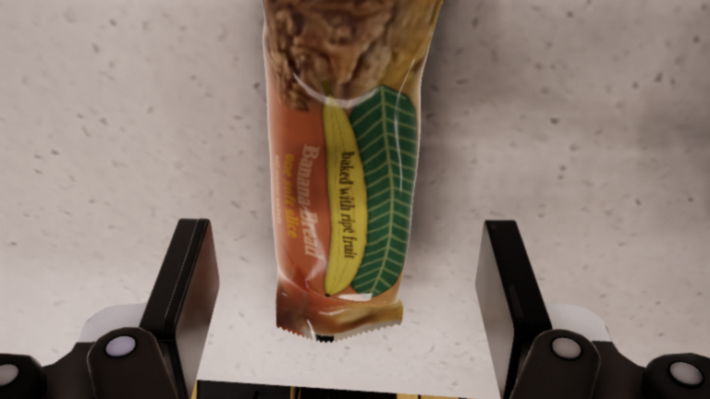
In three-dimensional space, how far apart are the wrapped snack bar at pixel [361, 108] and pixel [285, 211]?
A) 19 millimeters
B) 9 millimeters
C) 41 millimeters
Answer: C) 41 millimeters
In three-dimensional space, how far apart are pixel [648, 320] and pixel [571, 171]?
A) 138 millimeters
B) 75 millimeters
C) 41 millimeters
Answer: B) 75 millimeters
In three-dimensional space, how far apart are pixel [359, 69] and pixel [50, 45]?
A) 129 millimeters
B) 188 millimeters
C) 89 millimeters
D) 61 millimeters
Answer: C) 89 millimeters
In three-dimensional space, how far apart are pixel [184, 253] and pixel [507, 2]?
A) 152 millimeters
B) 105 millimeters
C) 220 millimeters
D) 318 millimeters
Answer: B) 105 millimeters
